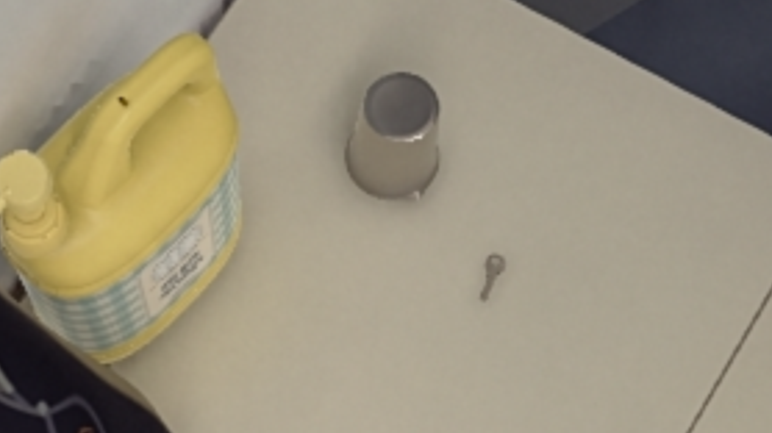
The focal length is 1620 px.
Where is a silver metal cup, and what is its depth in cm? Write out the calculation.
Location: (390, 129)
Edges: (350, 134), (438, 138)
Span in the image = √((438 - 350)² + (138 - 134)²) = 88 px
Actual span ≈ 5.6 cm
Depth = focal length · actual span / span in the image = 1620 · 5.6 / 88 = 103.1 cm
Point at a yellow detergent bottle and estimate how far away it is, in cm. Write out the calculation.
Location: (120, 190)
Edges: (33, 307), (232, 108)
Span in the image = √((232 - 33)² + (307 - 108)²) = 281 px
Actual span ≈ 16.1 cm
Depth = focal length · actual span / span in the image = 1620 · 16.1 / 281 = 92.8 cm
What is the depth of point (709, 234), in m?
1.012
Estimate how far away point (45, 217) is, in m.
0.824
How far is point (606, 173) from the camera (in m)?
1.029
